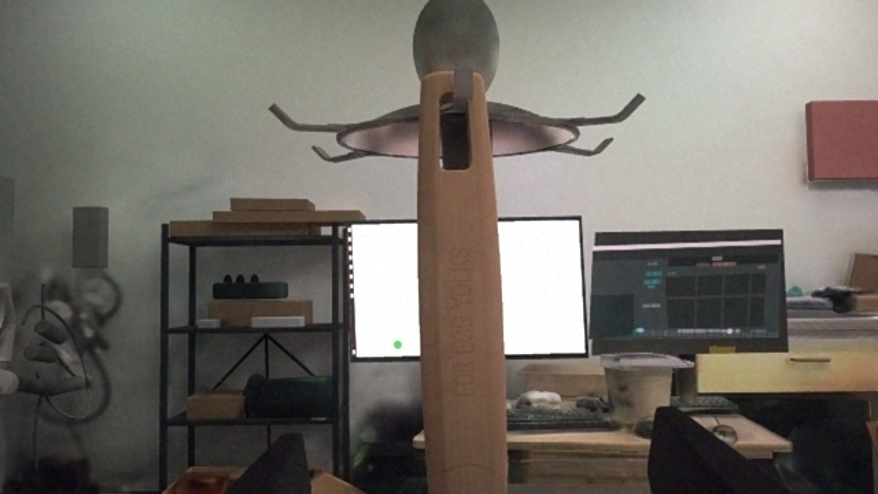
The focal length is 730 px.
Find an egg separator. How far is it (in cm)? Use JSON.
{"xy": [453, 435], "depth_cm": 18.9}
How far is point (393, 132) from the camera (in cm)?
26.8
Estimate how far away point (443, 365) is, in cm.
19.0
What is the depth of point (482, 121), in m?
0.196
